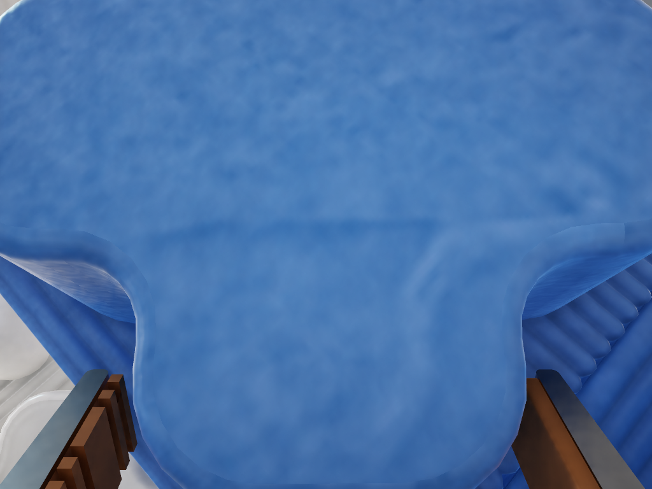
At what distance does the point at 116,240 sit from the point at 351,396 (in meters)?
0.04

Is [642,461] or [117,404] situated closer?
[117,404]

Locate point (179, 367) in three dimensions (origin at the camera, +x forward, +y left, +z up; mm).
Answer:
(75, 21, -18)

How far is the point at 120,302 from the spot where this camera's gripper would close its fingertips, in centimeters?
4.9

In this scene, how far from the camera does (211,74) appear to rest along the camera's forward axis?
9.3 centimetres

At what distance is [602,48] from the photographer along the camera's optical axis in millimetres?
94

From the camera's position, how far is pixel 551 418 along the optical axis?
8.1cm

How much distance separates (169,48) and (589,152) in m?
0.08

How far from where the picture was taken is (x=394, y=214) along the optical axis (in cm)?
8.3

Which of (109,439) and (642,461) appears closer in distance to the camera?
(109,439)

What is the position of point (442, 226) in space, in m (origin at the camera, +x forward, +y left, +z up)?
(0.082, -0.019, 0.003)

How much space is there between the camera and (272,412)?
0.07 meters

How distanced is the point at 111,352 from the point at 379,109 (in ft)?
0.28

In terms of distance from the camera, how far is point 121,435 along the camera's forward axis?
3.48 inches

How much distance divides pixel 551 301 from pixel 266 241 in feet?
0.22

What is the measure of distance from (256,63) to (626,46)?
68 millimetres

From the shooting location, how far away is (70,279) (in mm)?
94

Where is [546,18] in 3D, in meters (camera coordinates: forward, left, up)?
(0.097, -0.042, 0.043)

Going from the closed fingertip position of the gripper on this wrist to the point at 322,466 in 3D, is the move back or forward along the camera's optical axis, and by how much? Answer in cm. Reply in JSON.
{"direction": "back", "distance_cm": 2.3}

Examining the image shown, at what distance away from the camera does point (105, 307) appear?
11.4 centimetres

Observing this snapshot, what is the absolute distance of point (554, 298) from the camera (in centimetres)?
11.0

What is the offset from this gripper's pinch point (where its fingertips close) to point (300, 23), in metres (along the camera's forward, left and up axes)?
(0.004, 0.004, 0.071)

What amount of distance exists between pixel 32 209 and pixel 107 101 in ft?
0.07

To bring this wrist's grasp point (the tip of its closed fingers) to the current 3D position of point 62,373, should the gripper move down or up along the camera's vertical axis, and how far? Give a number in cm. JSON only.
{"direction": "down", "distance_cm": 3.8}
